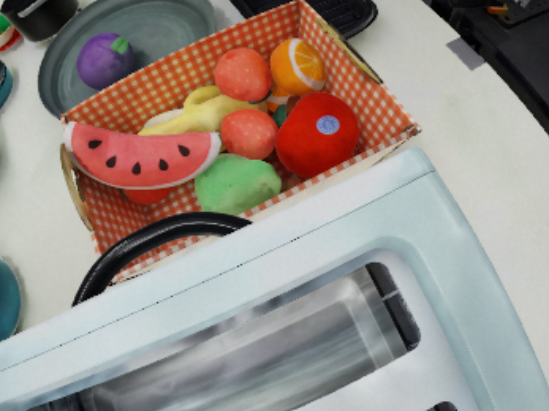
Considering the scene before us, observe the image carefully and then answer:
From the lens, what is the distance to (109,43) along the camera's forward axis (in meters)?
0.398

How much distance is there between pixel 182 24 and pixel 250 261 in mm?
430

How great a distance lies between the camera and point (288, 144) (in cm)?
31.9

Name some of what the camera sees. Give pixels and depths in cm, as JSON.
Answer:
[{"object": "plush strawberry", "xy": [241, 67], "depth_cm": 33.5}, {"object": "plush orange", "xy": [298, 59], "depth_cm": 32.6}, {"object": "watermelon toy", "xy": [90, 150], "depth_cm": 28.7}, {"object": "plush fruit toy", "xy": [307, 122], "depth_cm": 31.0}]

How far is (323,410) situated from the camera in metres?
0.150

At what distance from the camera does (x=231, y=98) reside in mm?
355

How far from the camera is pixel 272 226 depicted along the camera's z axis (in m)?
0.160

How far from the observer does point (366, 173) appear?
16.6cm

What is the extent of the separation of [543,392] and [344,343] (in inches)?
4.95

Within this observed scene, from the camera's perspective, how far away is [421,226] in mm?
156

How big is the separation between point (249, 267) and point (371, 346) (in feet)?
0.381

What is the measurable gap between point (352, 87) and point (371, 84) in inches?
1.03

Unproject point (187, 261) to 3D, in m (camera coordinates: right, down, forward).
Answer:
(-0.036, 0.023, 0.157)

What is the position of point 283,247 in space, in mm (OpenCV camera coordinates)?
(4, 17, 157)

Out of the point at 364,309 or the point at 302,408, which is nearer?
the point at 302,408

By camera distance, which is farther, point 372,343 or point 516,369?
point 372,343

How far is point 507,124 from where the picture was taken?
1.293ft
